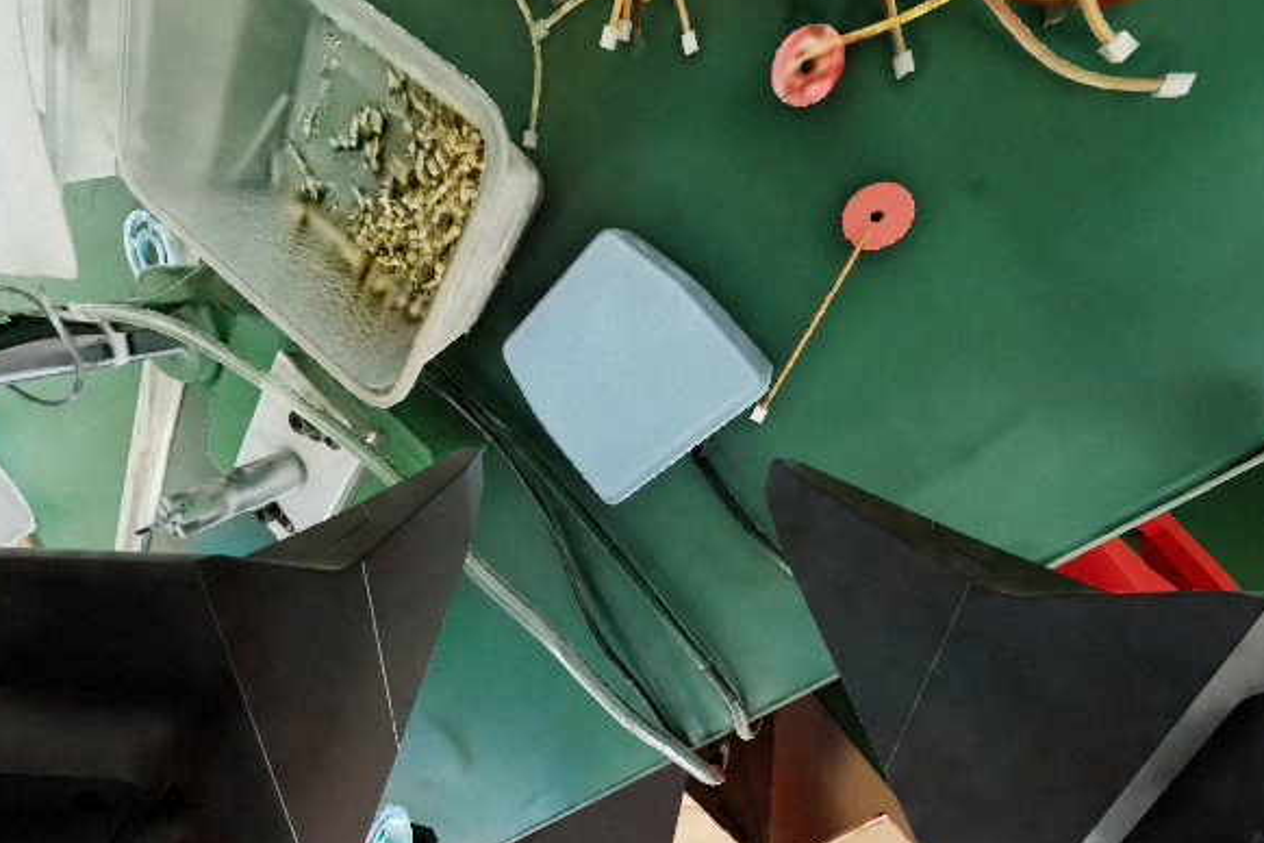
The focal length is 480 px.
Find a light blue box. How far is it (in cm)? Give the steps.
Location: (652, 385)
Edge pixels: (549, 290), (708, 448)
Span in pixels = sqrt((708 - 549)^2 + (448 - 290)^2) = 224 px
Physical span: about 8.8 cm
Distance from the camera = focal length * physical span / span in pixels = 480 * 8.8 / 224 = 18.9 cm
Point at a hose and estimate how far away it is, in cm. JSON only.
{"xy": [511, 602], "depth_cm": 19.2}
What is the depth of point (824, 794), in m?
0.833
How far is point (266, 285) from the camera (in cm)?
20.0
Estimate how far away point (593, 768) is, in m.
0.292
